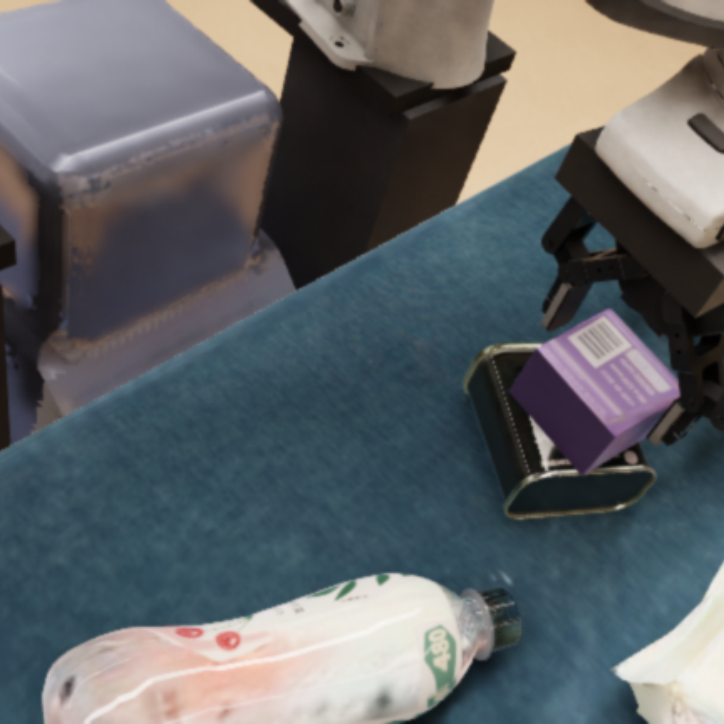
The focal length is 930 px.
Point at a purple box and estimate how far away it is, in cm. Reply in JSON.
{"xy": [602, 382], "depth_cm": 51.9}
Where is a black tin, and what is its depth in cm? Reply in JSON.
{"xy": [513, 443], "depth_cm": 53.9}
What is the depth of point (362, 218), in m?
0.87
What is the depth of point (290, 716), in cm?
39.2
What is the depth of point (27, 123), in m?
0.60
